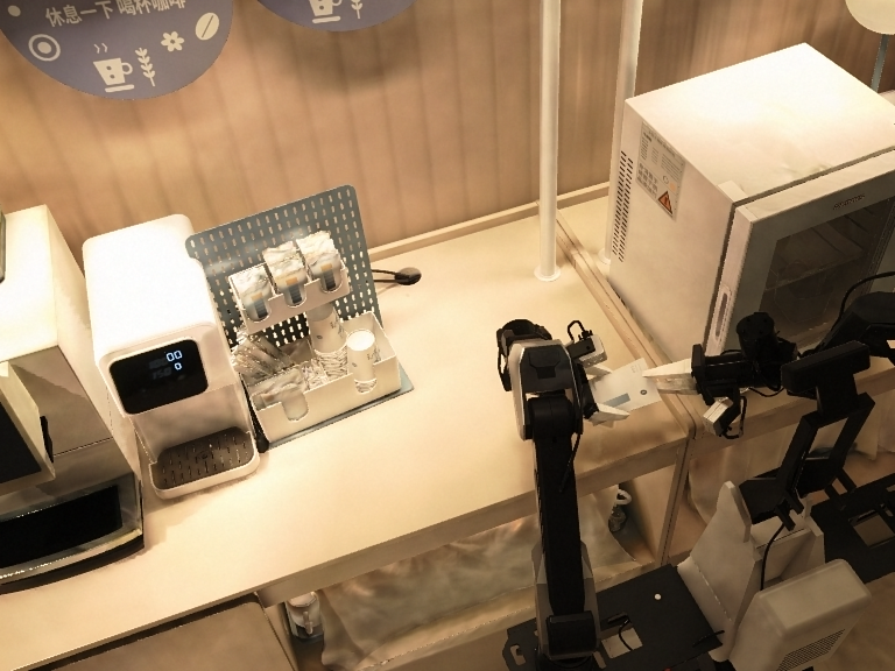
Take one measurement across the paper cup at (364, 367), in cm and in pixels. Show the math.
True span ≈ 12.4 cm
Edge pixels: (363, 329), (365, 392)
Span in pixels = √((365 − 363)² + (392 − 329)²) = 63 px
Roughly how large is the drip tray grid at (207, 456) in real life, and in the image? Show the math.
True span ≈ 18.6 cm
Edge pixels: (151, 475), (252, 441)
Span in pixels = √((252 − 151)² + (475 − 441)²) = 107 px
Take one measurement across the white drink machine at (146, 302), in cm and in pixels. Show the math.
True span ≈ 39.9 cm
Edge pixels: (120, 229), (195, 438)
Span in pixels = √((195 − 120)² + (438 − 229)²) = 222 px
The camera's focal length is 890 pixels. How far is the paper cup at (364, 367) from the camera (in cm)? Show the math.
Depth = focal length × true span / span in pixels = 890 × 12.4 / 63 = 175.2 cm
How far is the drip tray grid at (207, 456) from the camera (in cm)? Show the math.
Depth = focal length × true span / span in pixels = 890 × 18.6 / 107 = 154.7 cm
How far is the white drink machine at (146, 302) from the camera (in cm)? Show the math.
Depth = focal length × true span / span in pixels = 890 × 39.9 / 222 = 160.0 cm
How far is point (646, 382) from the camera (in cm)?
151.1
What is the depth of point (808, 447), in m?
1.085
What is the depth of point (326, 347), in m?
1.654
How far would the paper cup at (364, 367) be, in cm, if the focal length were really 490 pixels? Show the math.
Depth = focal length × true span / span in pixels = 490 × 12.4 / 63 = 96.4 cm
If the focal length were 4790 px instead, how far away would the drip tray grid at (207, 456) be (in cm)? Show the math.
Depth = focal length × true span / span in pixels = 4790 × 18.6 / 107 = 832.7 cm
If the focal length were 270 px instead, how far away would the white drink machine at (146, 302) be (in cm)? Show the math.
Depth = focal length × true span / span in pixels = 270 × 39.9 / 222 = 48.5 cm
